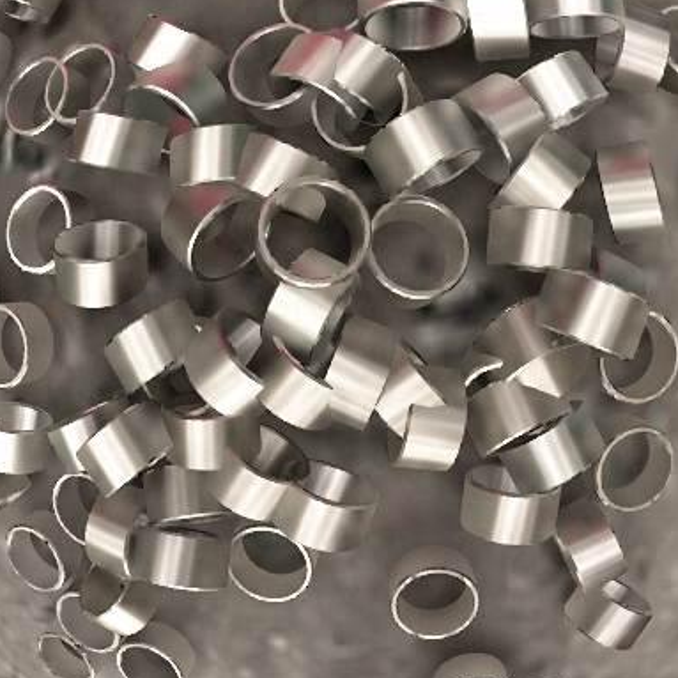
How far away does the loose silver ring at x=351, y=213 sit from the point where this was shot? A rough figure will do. 8 centimetres
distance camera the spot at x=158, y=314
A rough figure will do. 8 centimetres
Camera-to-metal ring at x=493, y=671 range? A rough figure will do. 9 centimetres
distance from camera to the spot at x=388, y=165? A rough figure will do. 7 centimetres
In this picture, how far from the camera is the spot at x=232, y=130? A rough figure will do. 8 centimetres
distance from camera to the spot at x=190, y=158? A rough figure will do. 8 centimetres
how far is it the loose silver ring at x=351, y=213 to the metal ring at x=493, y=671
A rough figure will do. 10 centimetres
